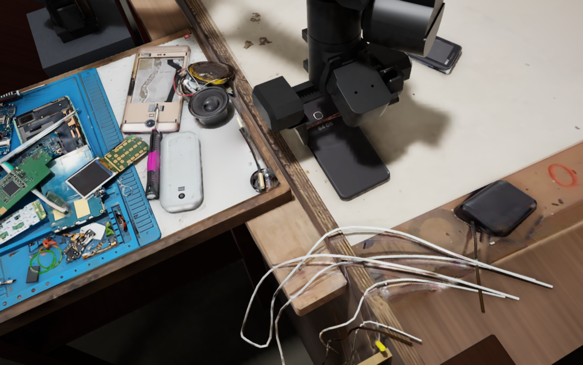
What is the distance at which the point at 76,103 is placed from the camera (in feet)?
2.14

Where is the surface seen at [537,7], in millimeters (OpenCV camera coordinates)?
(389, -276, 725)

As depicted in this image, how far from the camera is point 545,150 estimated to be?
1.970ft

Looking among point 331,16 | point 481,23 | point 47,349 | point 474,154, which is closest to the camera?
point 331,16

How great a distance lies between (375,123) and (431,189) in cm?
11.7

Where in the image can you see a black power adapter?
[504,213]

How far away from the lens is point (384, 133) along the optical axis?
0.61 metres

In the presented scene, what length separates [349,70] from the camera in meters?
0.48

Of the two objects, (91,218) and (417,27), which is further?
(91,218)

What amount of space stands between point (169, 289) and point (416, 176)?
1.820 ft

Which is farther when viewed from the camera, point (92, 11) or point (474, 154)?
point (92, 11)

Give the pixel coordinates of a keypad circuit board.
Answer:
[120, 153]

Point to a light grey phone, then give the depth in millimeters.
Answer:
(182, 197), 555 millimeters

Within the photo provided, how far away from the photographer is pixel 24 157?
0.60 m

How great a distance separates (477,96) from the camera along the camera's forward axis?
0.64 m

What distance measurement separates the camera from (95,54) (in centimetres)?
71.9

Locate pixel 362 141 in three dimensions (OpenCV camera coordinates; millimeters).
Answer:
(92, -53, 592)

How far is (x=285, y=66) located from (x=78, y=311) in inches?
24.36

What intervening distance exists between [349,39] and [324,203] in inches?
7.79

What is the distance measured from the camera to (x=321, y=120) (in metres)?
0.60

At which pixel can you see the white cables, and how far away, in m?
(294,260), 0.524 m
